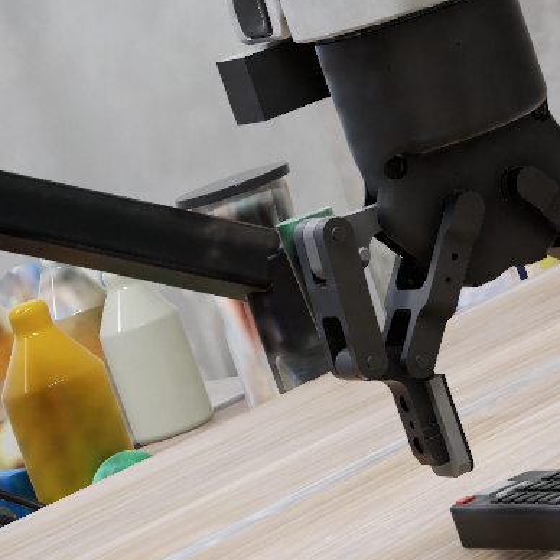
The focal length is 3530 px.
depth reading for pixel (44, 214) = 7 feet.
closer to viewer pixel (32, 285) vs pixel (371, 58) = Pixel (371, 58).
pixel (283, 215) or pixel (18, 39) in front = Pixel (283, 215).
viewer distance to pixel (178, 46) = 10 feet.
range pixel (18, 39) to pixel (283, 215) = 2 feet.
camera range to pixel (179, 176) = 10 feet.
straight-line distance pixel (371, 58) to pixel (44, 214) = 3 feet.
